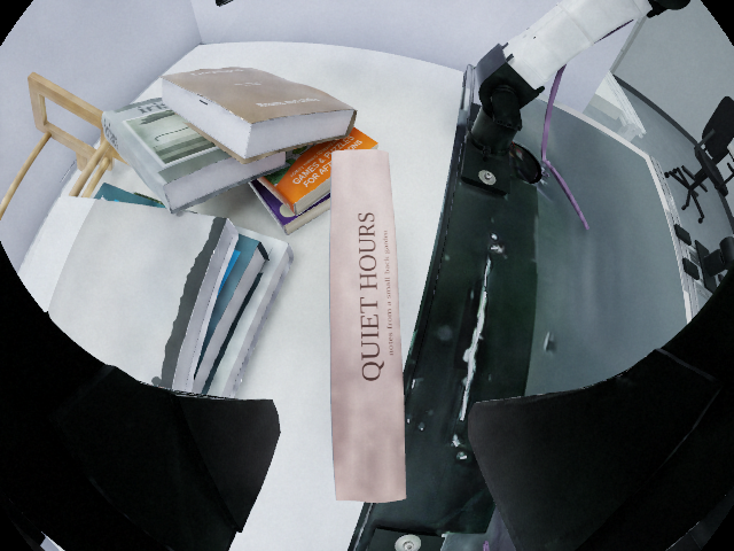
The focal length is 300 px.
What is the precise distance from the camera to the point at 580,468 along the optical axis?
0.04 meters

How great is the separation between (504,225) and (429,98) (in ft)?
0.92

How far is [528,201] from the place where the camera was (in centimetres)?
37.4

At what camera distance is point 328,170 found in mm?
313

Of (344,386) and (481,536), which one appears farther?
(481,536)

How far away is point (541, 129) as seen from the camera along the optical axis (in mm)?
461

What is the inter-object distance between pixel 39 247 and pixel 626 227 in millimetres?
866

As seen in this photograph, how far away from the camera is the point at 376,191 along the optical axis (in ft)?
0.61

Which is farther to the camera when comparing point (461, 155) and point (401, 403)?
point (461, 155)

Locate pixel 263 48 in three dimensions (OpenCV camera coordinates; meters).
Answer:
(-0.241, -0.526, 0.523)

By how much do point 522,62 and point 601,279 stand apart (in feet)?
1.02

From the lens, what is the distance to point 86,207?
21.6 cm

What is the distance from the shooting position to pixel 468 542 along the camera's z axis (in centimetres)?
21.1

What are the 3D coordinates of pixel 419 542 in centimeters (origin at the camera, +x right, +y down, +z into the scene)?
(5.0, 25.4, 20.1)

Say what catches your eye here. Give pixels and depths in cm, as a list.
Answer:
- pink book (369, 209): 17.9 cm
- grey book (150, 133): 22.3 cm
- wooden rack (107, 153): 31.8 cm
- brown book (280, 106): 24.2 cm

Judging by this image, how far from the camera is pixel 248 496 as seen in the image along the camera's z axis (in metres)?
0.06

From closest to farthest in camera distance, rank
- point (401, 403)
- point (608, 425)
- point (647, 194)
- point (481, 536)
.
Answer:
point (608, 425) < point (401, 403) < point (481, 536) < point (647, 194)
